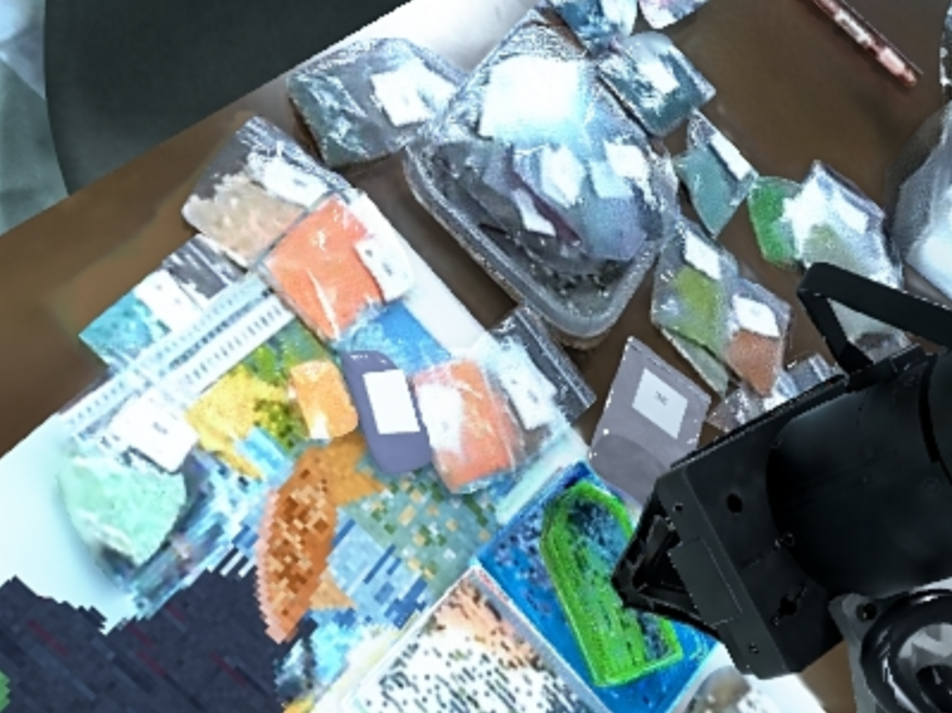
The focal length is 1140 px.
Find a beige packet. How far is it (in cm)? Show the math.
Location: (270, 201)
Edges: (217, 157), (293, 223)
Size in pixels = √((293 − 217)² + (223 − 157)²) = 101 px
Real size ≈ 4.2 cm
Depth = focal length × real size ÷ size in pixels = 1140 × 4.2 ÷ 101 = 47.4 cm
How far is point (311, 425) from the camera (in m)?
0.449
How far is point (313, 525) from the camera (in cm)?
44.0
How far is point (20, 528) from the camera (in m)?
0.385
